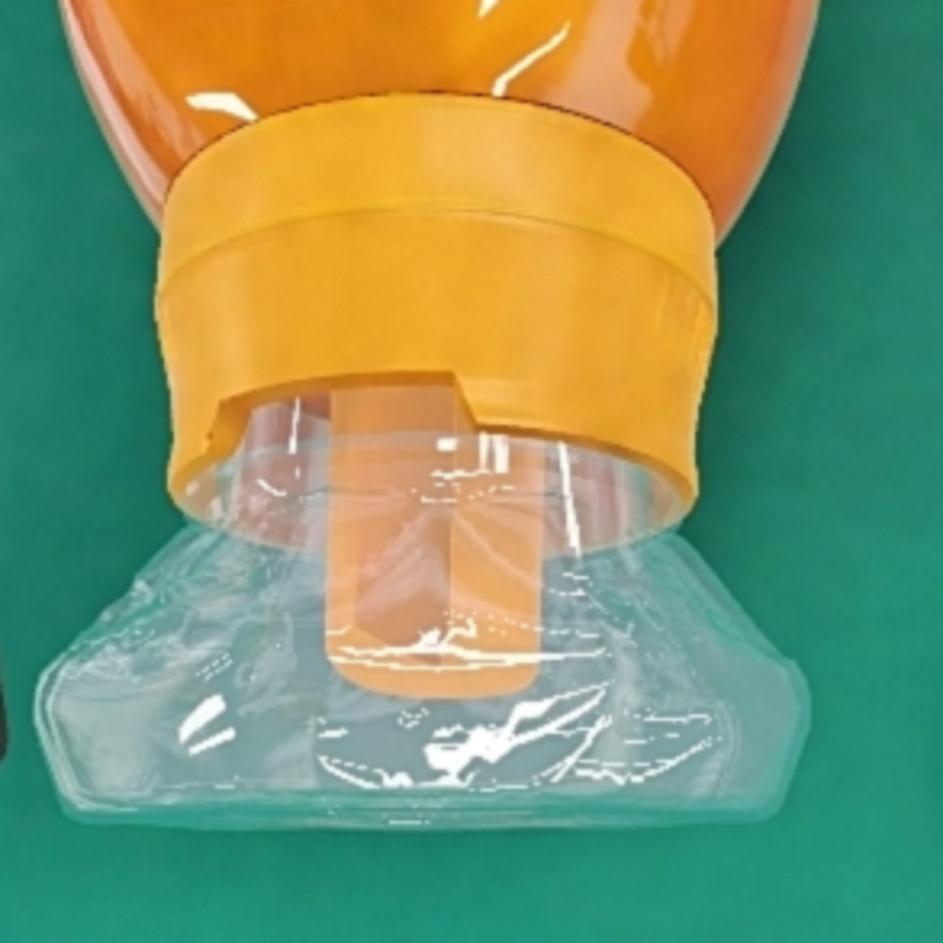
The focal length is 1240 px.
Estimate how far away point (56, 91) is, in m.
0.206
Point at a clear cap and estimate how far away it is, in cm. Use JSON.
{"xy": [442, 613], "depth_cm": 8.4}
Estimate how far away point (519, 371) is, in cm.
9.9
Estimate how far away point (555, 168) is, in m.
0.103
